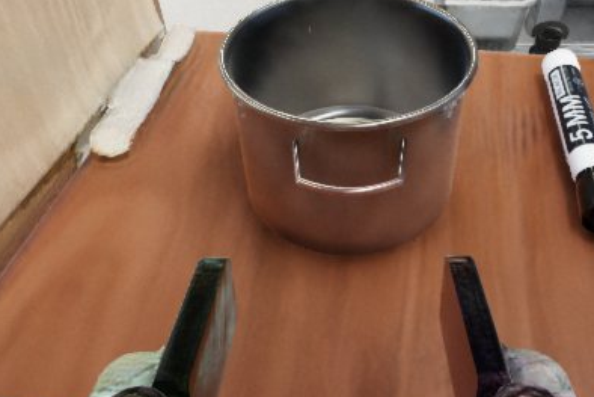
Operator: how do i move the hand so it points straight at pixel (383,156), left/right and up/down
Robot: 1.4cm to the right, 0.3cm up
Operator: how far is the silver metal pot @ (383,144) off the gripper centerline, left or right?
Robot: 1.4cm to the right
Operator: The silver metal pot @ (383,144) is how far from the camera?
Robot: about 18.5cm
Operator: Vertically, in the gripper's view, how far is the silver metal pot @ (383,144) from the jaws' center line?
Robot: 0.9cm up
